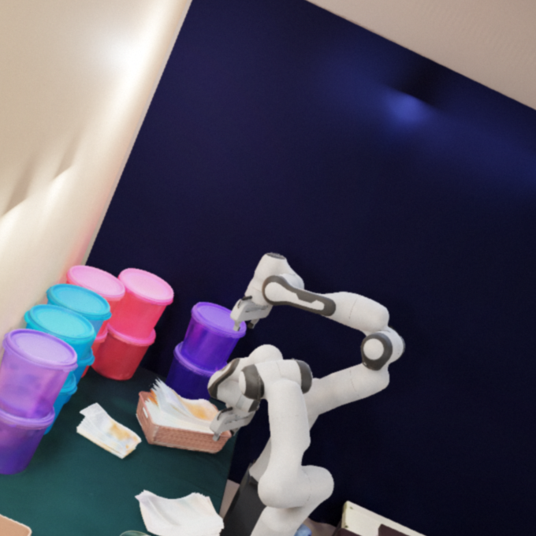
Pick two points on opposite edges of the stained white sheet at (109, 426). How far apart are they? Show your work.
True size ≈ 19.7 cm
Edges: (86, 407), (132, 445)
Apparent size = √((132 − 86)² + (445 − 407)²) = 60 px
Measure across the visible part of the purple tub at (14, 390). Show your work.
True size ≈ 18.1 cm
Edges: (0, 367), (58, 395)
Apparent size = √((58 − 0)² + (395 − 367)²) = 64 px
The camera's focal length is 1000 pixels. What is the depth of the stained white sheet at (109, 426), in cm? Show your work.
Depth = focal length × true size / apparent size = 1000 × 19.7 / 60 = 328.3 cm
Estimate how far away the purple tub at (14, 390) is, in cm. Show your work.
Depth = focal length × true size / apparent size = 1000 × 18.1 / 64 = 282.8 cm
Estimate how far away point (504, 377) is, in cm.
374.5
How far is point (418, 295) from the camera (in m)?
3.691
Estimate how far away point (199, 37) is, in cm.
349.9
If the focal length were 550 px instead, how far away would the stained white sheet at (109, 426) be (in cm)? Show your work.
Depth = focal length × true size / apparent size = 550 × 19.7 / 60 = 180.6 cm
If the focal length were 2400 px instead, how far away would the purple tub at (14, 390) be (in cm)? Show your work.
Depth = focal length × true size / apparent size = 2400 × 18.1 / 64 = 678.8 cm
